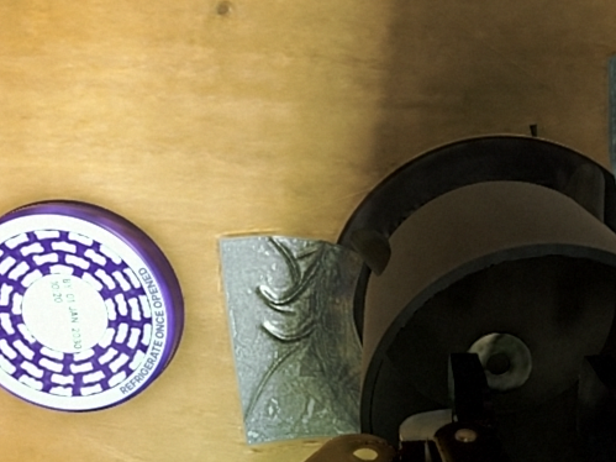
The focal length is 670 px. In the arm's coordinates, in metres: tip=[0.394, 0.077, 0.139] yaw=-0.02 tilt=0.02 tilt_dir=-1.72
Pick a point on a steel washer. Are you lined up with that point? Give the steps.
Steel washer: pixel (516, 362)
Spot straight below the gripper: (501, 325)
Gap right in the picture ≈ 0.005 m
Gap up in the picture ≈ -0.011 m
Picture right, in the arm's axes = (cos(yaw), sin(yaw)) = (cos(-0.02), sin(-0.02)) = (1.000, -0.020)
Picture up, in the arm's axes = (-sin(yaw), cos(yaw)) = (0.020, 1.000)
Move = gap right × picture right + gap up × picture up = 0.005 × (1.000, -0.020) + (-0.011) × (0.020, 1.000) = (0.005, -0.011) m
Goal = tip + move = (0.394, 0.077) + (0.005, -0.011) = (0.399, 0.066) m
Distance to move = √(0.005² + (-0.011)²) = 0.012 m
Lined up (within 0.02 m)? 0.012 < 0.02, so yes
